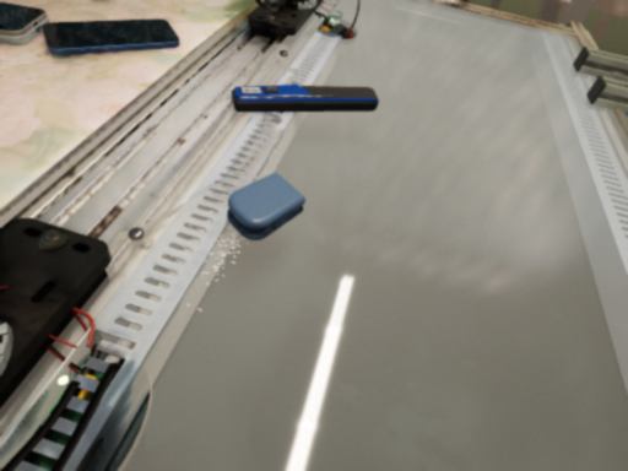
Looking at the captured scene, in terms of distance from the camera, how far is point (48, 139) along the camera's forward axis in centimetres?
35.7

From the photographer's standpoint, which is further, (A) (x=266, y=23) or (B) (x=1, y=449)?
(A) (x=266, y=23)

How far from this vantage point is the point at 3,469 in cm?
19.0

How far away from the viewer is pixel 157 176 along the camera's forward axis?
1.128 feet

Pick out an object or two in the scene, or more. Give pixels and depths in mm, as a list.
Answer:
- light blue phone case (21, 41): 455 mm

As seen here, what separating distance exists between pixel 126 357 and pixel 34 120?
27.1cm

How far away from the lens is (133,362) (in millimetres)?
232

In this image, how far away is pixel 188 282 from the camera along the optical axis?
10.77 inches

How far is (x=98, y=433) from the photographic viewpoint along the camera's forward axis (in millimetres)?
206

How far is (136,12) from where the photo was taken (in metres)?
0.560

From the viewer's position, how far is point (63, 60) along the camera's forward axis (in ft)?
1.473

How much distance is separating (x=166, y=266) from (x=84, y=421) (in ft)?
0.346

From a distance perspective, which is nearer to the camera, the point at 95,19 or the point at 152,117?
the point at 152,117

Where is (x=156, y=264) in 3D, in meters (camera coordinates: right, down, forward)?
(-0.111, 0.020, 0.280)

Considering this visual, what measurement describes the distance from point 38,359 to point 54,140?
0.710ft

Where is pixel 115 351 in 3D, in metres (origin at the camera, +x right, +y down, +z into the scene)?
(-0.117, 0.069, 0.236)

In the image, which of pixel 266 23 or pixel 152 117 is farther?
pixel 266 23
